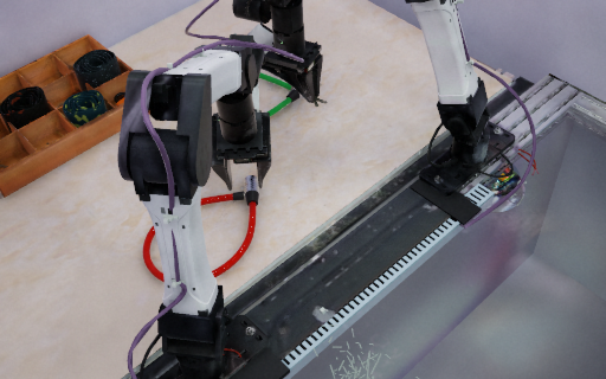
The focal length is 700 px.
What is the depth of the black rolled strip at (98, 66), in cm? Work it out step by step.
Actual size ≈ 8.8 cm
Opposite edges: (75, 75), (116, 60)
Apparent size = √((116 − 75)² + (75 − 60)²) = 44 px
Distance = focal length × actual size ÷ apparent size = 700 × 8.8 ÷ 44 = 140.0 cm
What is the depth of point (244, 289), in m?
1.132
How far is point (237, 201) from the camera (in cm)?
124.7
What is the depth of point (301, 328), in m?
1.068
